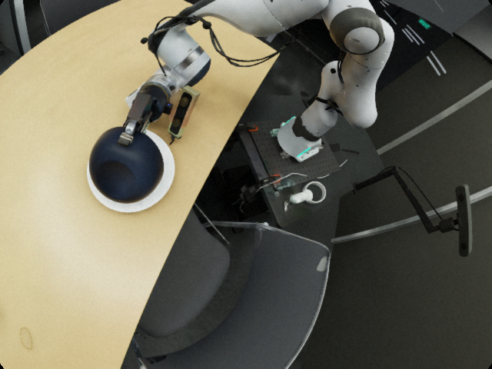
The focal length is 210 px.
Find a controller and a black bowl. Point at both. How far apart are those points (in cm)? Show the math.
Controller: at (297, 198), depth: about 77.6 cm
Black bowl: at (141, 172), depth: about 35.2 cm
Difference in the image plane: about 39.5 cm
Depth difference = 77.6 - 35.2 = 42.4 cm
Distance = sqrt(difference in the image plane^2 + depth difference^2) = sqrt(39.5^2 + 42.4^2) = 57.9 cm
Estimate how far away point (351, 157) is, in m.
1.127
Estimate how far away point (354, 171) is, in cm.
109.0
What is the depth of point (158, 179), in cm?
40.4
